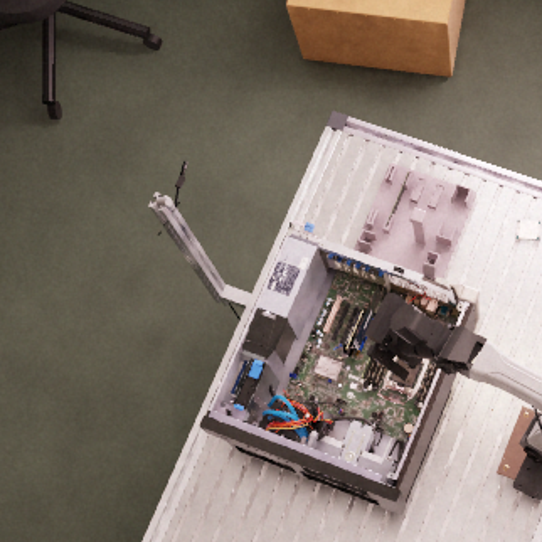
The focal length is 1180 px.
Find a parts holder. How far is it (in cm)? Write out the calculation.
Pixel: (430, 244)
Edge pixels: (373, 203), (459, 237)
Size in pixels = √((459 - 373)² + (237 - 203)²) = 92 px
Physical size ≈ 20.7 cm
Depth = focal length · physical size / size in pixels = 1180 · 20.7 / 92 = 265.5 cm
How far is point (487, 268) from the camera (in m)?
2.589
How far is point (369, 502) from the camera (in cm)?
246.9
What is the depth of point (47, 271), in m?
3.521
